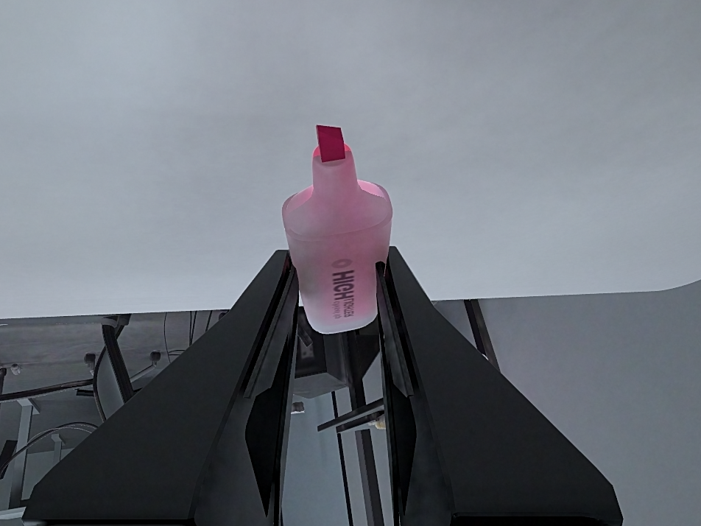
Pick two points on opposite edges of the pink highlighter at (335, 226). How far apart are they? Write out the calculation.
Real size ≈ 2.3 cm
Endpoints: (286, 238), (392, 214)
Size in pixels = √((392 − 286)² + (238 − 214)²) = 109 px
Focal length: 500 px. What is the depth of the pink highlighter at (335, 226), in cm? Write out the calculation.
Distance = focal length × real size ÷ size in pixels = 500 × 2.3 ÷ 109 = 10.6 cm
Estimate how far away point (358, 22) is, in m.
0.189
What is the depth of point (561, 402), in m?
1.362
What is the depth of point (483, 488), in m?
0.061
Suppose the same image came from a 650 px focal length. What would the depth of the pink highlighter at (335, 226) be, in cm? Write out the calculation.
Distance = focal length × real size ÷ size in pixels = 650 × 2.3 ÷ 109 = 13.7 cm
